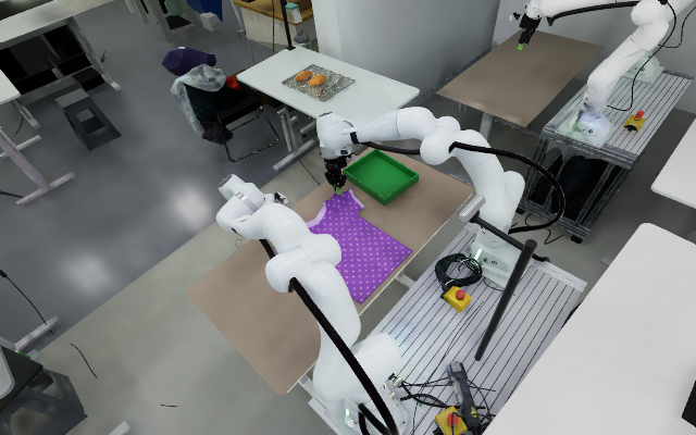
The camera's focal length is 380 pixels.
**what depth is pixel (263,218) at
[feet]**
4 feet

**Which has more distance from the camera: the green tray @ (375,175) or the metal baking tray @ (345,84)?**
the metal baking tray

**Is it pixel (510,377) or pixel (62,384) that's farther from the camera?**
pixel (62,384)

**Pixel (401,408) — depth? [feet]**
4 feet

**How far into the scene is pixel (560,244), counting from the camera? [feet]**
8 feet

